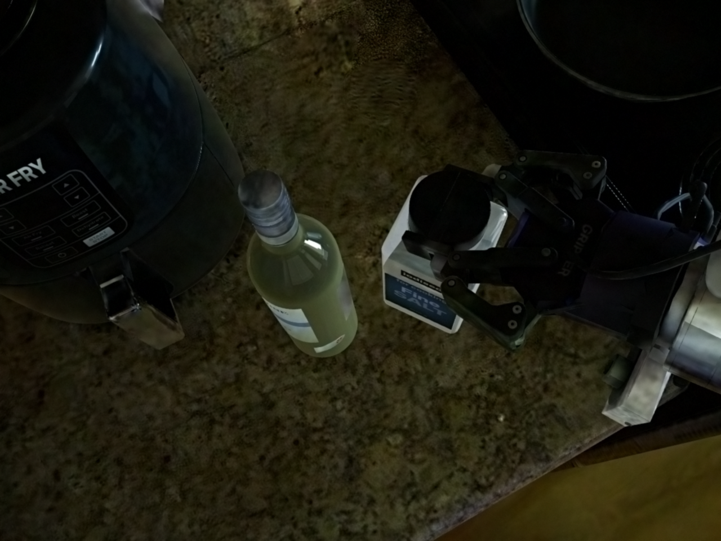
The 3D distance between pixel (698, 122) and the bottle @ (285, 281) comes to 0.491 metres.
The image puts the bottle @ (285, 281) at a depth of 0.468 metres.
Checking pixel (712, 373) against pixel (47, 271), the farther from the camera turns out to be pixel (47, 271).
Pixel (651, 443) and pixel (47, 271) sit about 0.731 metres from each other.
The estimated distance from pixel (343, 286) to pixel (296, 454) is 0.206 metres.
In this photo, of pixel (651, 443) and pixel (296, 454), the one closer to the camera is pixel (296, 454).
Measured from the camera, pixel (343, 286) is 0.531 metres away.
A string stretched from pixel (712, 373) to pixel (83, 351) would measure 0.602 metres.
